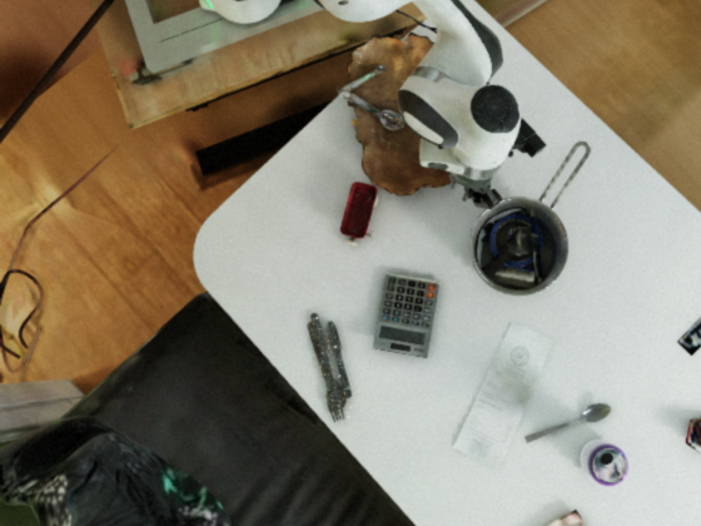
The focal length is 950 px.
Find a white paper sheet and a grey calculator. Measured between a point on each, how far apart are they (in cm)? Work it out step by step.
White paper sheet: at (520, 353), depth ~ 169.8 cm
Grey calculator: at (398, 301), depth ~ 171.8 cm
Difference across the image ~ 23.6 cm
Depth difference = 171.8 - 169.8 = 2.0 cm
Distance = sqrt(difference across the image**2 + depth difference**2) = sqrt(23.6**2 + 2.0**2) = 23.7 cm
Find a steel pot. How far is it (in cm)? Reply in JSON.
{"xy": [560, 252], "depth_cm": 166.0}
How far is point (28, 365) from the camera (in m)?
2.464
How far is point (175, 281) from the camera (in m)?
2.500
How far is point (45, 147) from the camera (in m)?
2.603
